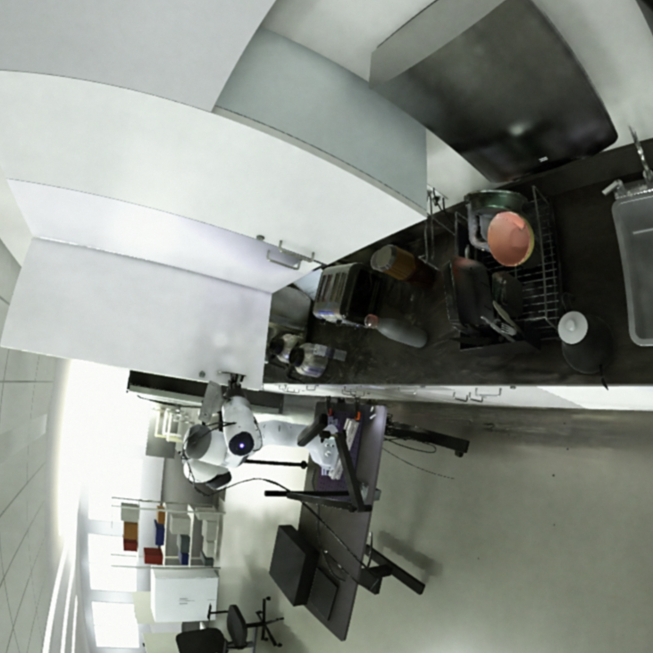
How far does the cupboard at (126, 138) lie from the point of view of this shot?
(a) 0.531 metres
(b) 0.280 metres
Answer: (a)
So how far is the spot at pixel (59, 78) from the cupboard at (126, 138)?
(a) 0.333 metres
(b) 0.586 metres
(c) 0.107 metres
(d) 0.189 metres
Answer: (d)
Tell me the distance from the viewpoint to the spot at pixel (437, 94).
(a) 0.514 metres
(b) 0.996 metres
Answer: (a)
